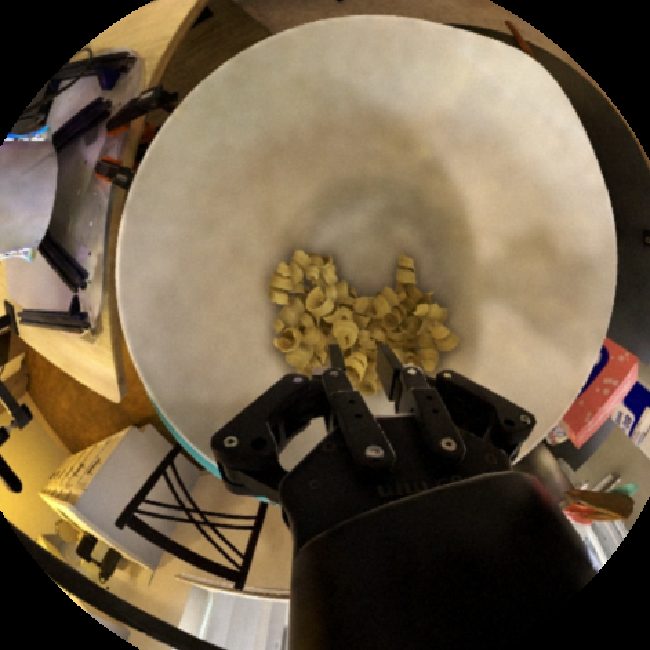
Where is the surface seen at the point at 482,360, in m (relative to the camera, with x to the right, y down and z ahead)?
(0.136, 0.031, 0.189)

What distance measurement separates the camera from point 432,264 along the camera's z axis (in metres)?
0.235

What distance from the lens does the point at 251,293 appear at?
205 millimetres

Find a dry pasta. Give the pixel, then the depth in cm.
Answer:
(329,307), 22.0 cm

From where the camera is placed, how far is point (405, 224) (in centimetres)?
22.4

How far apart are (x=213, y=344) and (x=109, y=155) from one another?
0.281 meters

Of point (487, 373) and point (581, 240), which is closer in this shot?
point (581, 240)

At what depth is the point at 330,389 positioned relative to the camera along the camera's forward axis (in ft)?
0.357

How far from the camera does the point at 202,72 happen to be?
662mm

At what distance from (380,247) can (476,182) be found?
111 millimetres

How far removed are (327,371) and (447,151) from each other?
6.73 inches

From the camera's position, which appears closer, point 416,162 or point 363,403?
point 363,403

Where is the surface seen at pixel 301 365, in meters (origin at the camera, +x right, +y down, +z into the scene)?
(-0.019, 0.033, 0.206)

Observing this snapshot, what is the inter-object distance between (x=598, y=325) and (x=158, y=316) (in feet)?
0.884

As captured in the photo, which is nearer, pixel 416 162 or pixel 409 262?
pixel 416 162

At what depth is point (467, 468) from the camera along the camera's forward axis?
6.5 cm

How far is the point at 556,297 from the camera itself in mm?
126

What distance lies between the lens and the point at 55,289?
0.787ft
